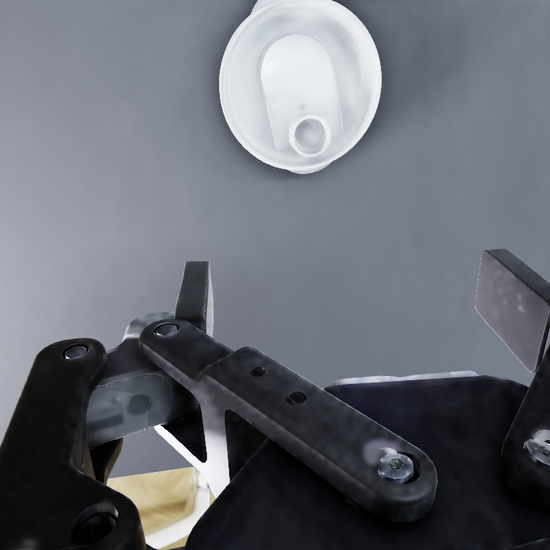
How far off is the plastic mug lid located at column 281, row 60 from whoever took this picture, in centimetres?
Around 26.8 cm.
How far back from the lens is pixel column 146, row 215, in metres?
Its depth is about 0.313 m.
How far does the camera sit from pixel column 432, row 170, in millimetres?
Pixel column 432, row 170 sits about 310 mm away.
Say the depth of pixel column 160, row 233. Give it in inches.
The depth is 12.5 in.
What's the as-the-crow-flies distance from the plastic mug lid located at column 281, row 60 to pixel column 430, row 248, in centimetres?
Best guess: 15.2 cm.
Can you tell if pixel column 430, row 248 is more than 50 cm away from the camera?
Nope
